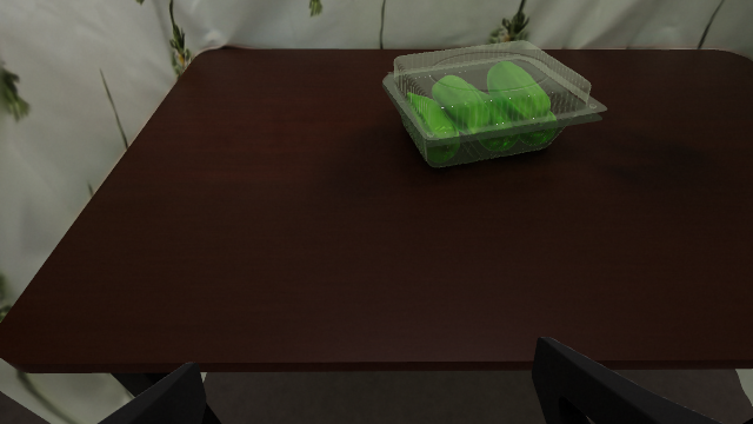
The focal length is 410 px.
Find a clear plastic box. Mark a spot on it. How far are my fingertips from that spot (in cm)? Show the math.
Where the fingertips would meet: pixel (370, 367), depth: about 10.9 cm
Clear plastic box: pixel (434, 100), depth: about 43.0 cm
Ahead = object depth - fingertip depth = 43.0 - 10.9 = 32.1 cm
Right of the fingertips: about 6.3 cm
Down from the fingertips: about -15.9 cm
Straight-line distance = sqrt(ahead^2 + right^2 + down^2) = sqrt(32.1^2 + 6.3^2 + (-15.9)^2) = 36.4 cm
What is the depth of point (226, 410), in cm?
99.9
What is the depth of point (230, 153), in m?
0.517
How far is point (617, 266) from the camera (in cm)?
39.0
